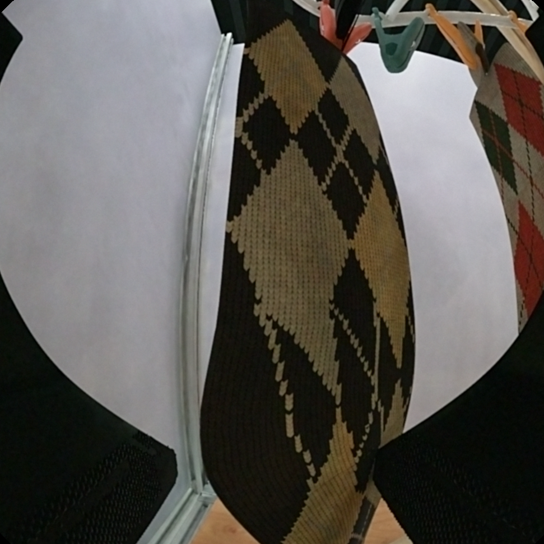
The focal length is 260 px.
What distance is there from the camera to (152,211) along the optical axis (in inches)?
10.96

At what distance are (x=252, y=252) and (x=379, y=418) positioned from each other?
6.5cm

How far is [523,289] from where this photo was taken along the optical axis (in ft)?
0.28

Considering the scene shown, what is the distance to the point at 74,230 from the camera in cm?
15.9

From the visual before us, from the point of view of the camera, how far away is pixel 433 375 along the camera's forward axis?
1.084 feet

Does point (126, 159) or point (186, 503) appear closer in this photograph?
point (126, 159)

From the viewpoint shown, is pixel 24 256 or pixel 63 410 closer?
pixel 63 410

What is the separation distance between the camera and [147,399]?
0.812ft

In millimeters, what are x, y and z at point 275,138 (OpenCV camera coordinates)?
(1, -36, 64)

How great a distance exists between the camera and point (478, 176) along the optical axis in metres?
0.37

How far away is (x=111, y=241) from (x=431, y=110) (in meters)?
0.62

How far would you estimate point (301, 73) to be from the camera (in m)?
0.07

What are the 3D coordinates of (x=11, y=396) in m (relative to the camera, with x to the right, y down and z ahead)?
(-0.036, 0.017, 0.020)

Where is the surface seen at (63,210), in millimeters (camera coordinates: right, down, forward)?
(-155, -46, 146)

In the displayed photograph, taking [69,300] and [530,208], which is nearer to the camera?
[530,208]

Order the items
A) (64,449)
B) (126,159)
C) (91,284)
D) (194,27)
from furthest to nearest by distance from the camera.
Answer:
(194,27) → (126,159) → (91,284) → (64,449)

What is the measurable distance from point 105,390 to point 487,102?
1.150 feet

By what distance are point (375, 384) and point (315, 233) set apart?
4.8cm

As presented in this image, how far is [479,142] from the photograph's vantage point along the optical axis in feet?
1.26

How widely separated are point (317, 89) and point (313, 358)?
86mm

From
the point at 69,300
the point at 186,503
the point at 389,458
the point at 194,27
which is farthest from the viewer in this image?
the point at 194,27

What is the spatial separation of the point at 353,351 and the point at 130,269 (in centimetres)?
24.1

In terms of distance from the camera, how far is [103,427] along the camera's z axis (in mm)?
40
